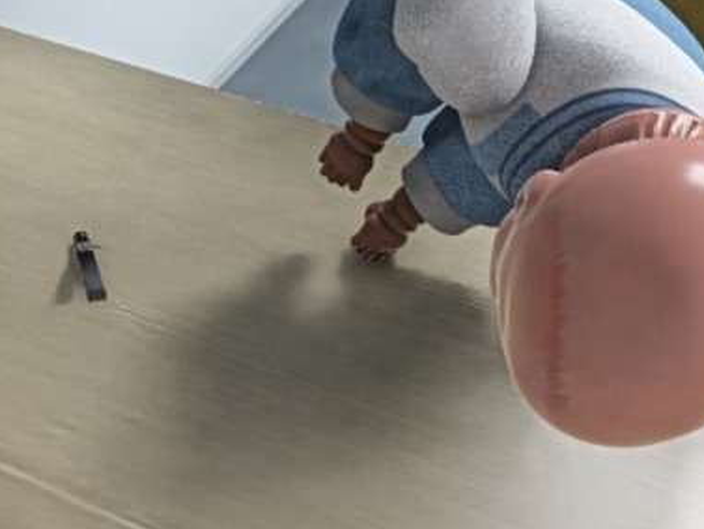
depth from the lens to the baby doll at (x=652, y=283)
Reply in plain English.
Close to 47.7 cm.

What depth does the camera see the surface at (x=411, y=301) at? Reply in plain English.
82.9 cm or so.

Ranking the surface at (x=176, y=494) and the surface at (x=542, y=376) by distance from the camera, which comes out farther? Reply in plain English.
The surface at (x=176, y=494), I'd say.

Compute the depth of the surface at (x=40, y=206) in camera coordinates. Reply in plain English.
Roughly 86.8 cm from the viewpoint.

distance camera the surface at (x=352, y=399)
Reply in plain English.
75.4 cm from the camera.

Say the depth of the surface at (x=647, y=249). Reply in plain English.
Around 48.0 cm.

